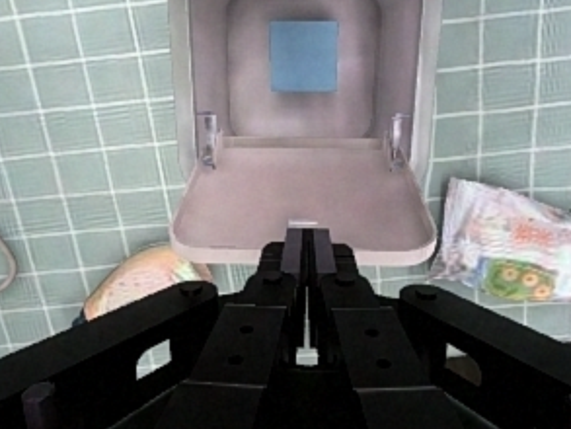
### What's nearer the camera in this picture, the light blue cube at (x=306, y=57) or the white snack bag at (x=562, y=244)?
The light blue cube

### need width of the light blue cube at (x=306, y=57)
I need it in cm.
5.1 cm

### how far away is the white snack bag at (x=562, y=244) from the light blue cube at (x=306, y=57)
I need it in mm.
274 mm

